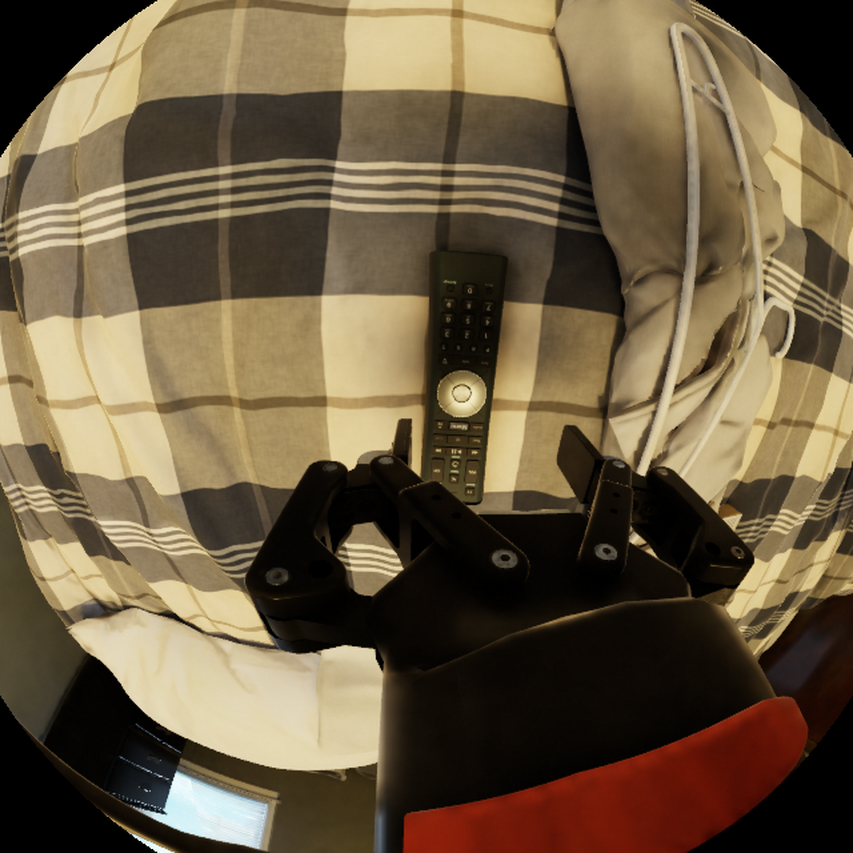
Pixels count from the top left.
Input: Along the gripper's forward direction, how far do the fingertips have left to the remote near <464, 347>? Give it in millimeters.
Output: 69 millimeters
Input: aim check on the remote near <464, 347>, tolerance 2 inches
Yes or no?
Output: yes
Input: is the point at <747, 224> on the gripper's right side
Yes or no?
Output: yes
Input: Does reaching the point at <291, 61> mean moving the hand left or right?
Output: left
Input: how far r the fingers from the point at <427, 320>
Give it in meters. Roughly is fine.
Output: 0.10 meters
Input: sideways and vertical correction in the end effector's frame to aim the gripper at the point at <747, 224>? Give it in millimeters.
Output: 206 millimeters right and 147 millimeters up
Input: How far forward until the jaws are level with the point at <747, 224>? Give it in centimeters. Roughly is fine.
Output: 4 centimeters
